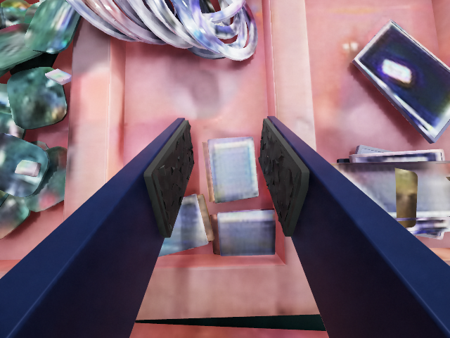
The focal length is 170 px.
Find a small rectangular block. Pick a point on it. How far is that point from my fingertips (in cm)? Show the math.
Where the fingertips would meet: pixel (226, 141), depth ~ 9.2 cm
Small rectangular block: pixel (234, 169), depth ~ 10.0 cm
Forward = object depth - fingertip depth = 10.0 - 9.2 = 0.8 cm
Right of the fingertips ~ 0.5 cm
Down from the fingertips ~ 1.5 cm
Total distance = sqrt(forward**2 + right**2 + down**2) = sqrt(0.8**2 + 0.5**2 + 1.5**2) = 1.8 cm
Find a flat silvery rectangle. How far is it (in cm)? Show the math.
Pixel: (405, 205)
Opposite edges: (406, 170), (406, 217)
Size in the image = 217 - 170 = 47 px
Actual size ~ 2.4 cm
Depth = focal length * actual size / size in the image = 170 * 2.4 / 47 = 8.7 cm
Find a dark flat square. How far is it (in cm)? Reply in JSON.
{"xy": [411, 84], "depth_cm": 9.9}
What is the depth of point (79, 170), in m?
0.091
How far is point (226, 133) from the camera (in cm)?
10.6
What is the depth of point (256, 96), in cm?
10.8
